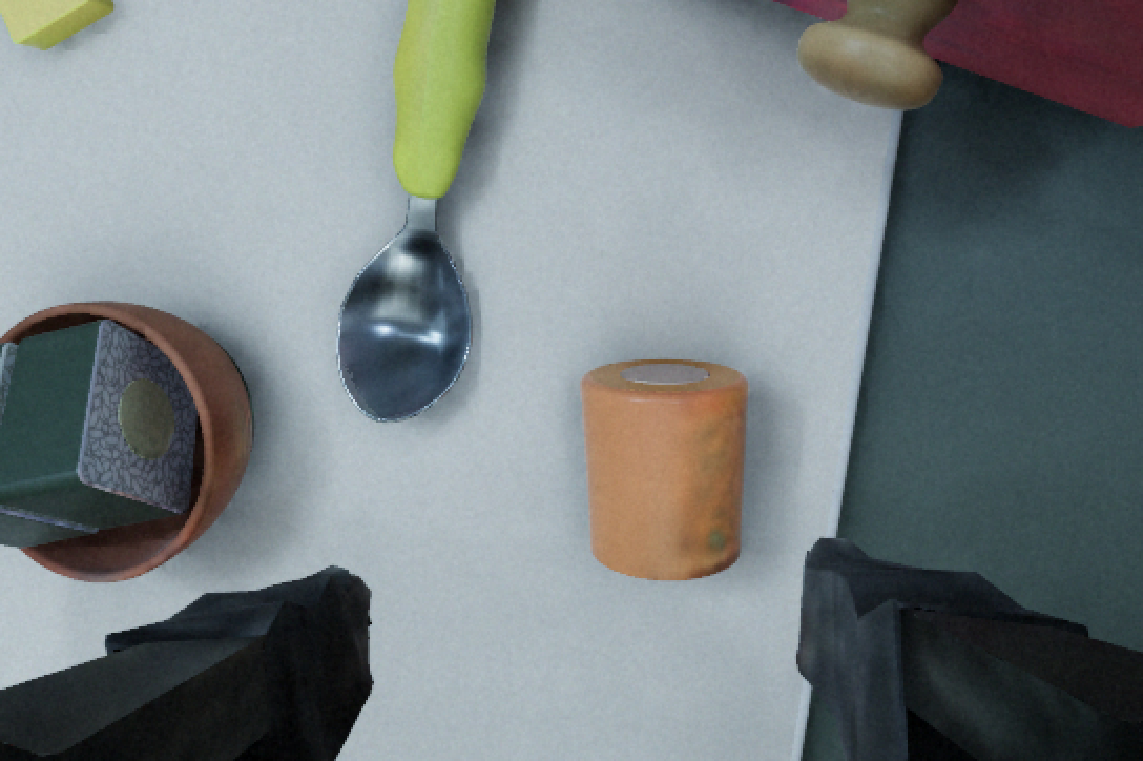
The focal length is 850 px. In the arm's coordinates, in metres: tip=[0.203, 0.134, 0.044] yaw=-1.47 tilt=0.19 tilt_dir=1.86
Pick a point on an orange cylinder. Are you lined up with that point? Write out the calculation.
Orange cylinder: at (677, 467)
Going straight down, the gripper lands at: (643, 469)
Offset right in the picture ≈ 0.007 m
Offset up in the picture ≈ 0.000 m
Picture right, in the arm's axes = (cos(yaw), sin(yaw)) = (cos(-1.47), sin(-1.47)) = (0.101, -0.995)
Picture up, in the arm's axes = (-sin(yaw), cos(yaw)) = (0.995, 0.101)
Move = offset right * picture right + offset up * picture up = 0.007 * (0.101, -0.995) + 0.000 * (0.995, 0.101) = (0.001, -0.007) m
Target = tip + move = (0.203, 0.134) + (0.001, -0.007) = (0.204, 0.127) m
Distance to move = sqrt(0.001^2 + (-0.007)^2) = 0.007 m
Lined up (within 0.02 m)? 0.007 < 0.02, so yes
